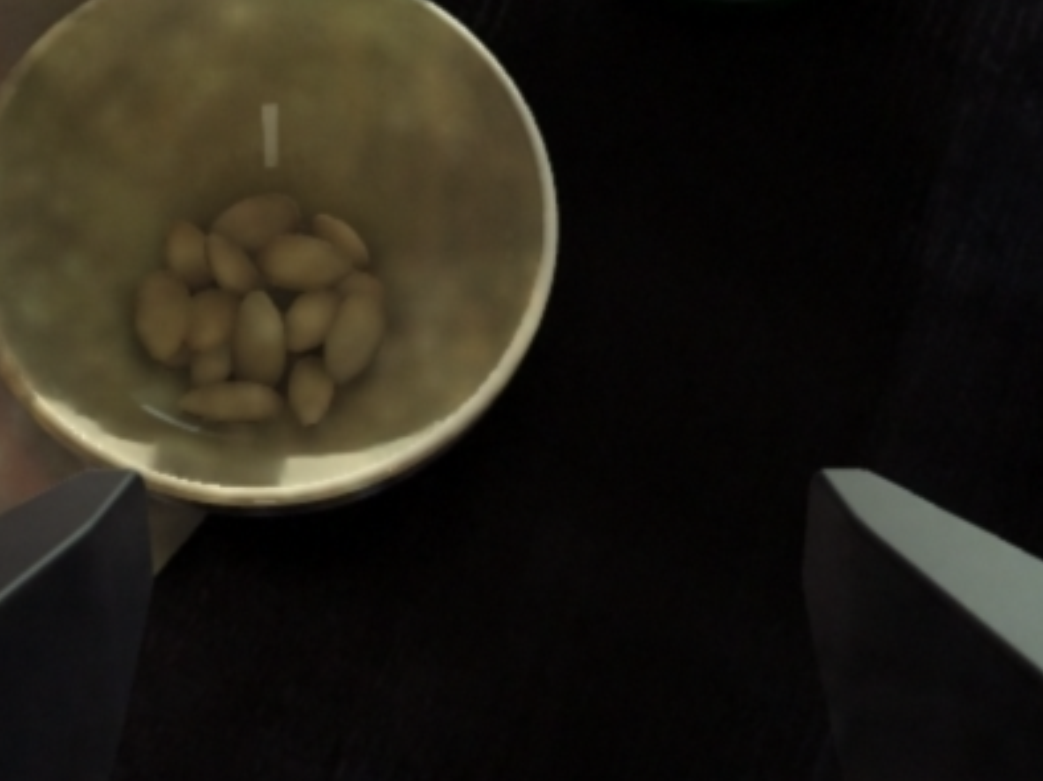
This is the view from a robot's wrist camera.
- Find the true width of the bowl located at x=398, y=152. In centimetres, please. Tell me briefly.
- It measures about 11.5 cm.
